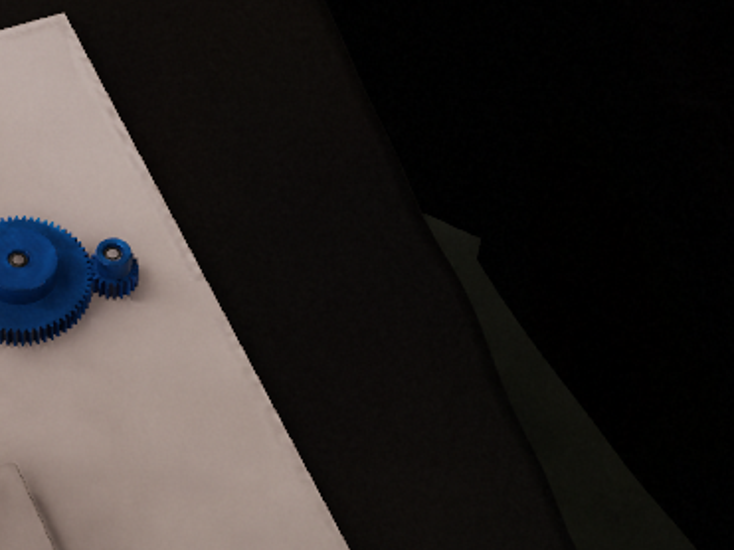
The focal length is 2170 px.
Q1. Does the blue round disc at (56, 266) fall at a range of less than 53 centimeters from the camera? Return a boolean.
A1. False

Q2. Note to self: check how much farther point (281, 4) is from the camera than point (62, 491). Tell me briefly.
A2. 17.8 centimeters.

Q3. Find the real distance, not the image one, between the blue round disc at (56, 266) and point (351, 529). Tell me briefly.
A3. 16.8 centimeters or so.

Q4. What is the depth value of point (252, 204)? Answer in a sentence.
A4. It's about 98.5 centimeters away.

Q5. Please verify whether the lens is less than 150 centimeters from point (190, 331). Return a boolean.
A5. True

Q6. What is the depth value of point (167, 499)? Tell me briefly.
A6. Close to 88.2 centimeters.

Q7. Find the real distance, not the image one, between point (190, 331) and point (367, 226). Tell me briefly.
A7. Around 10.1 centimeters.

